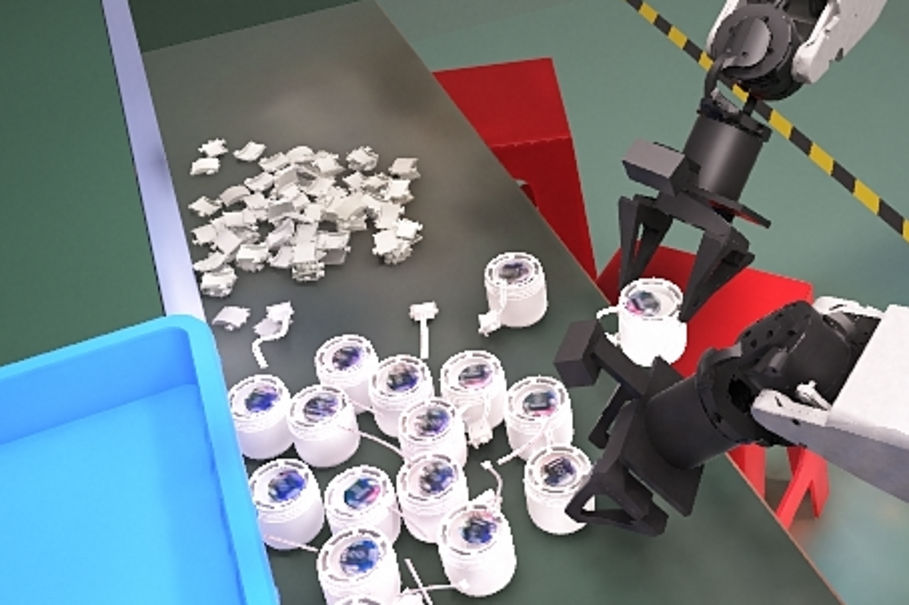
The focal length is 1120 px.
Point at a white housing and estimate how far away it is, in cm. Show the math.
Pixel: (287, 485)
Edge pixels: (278, 460), (298, 546)
Apparent size = √((298 − 278)² + (546 − 460)²) = 88 px
Physical size ≈ 6.9 cm
Distance = focal length × physical size ÷ apparent size = 1120 × 6.9 ÷ 88 = 87.8 cm
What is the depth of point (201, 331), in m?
0.973
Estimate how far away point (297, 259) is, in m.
1.119
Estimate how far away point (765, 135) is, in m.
0.874
